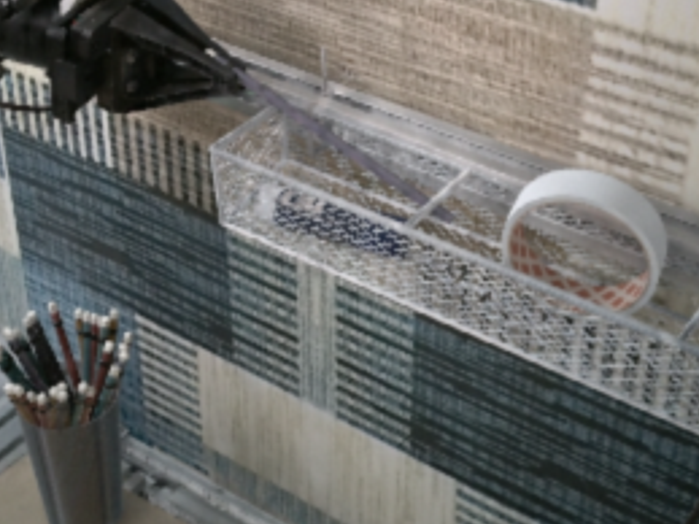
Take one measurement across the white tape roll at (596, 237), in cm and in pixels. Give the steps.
True size ≈ 8.4 cm
Edges: (516, 203), (663, 265)
Apparent size = √((663 - 516)² + (265 - 203)²) = 160 px
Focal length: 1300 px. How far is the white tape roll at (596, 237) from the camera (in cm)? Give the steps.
Distance from the camera = focal length · true size / apparent size = 1300 · 8.4 / 160 = 68.2 cm
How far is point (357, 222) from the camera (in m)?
0.739
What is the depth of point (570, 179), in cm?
68.9
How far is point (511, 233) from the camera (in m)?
0.707
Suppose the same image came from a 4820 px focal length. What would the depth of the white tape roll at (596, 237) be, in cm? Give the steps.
Distance from the camera = focal length · true size / apparent size = 4820 · 8.4 / 160 = 253.1 cm
